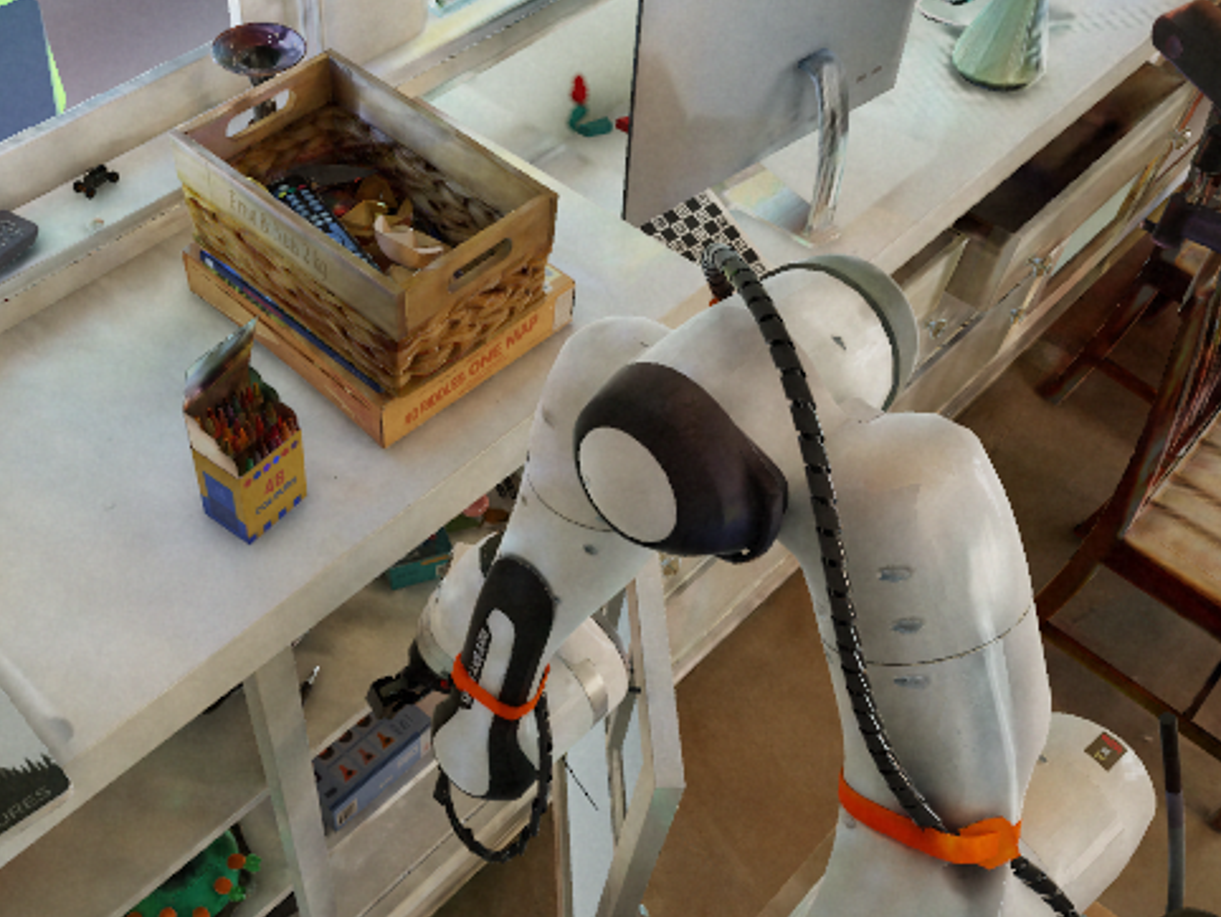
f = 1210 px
Q1. Give your best guess for how wide the brown woven basket @ (234, 224) is.
A1. 0.7 feet

Q2. The orange brown game box @ (431, 406) and the monitor @ (728, 41): which is further from the camera?
A2. the monitor

Q3. Report the depth value at the pale green fluted vase @ (1014, 64).
A3. 5.8 feet

Q4. What's the length of the vector from the orange brown game box @ (431, 406) to the brown woven basket @ (234, 224)?
A4. 0.8 feet

